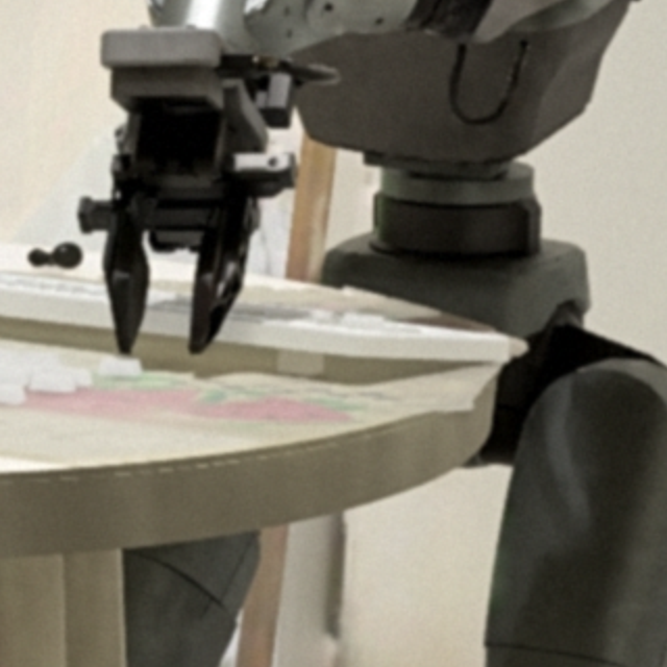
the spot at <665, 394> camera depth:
1.86 m.
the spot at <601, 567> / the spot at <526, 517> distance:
0.05 m.
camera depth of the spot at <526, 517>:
1.85 m.
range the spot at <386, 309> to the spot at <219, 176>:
0.26 m.
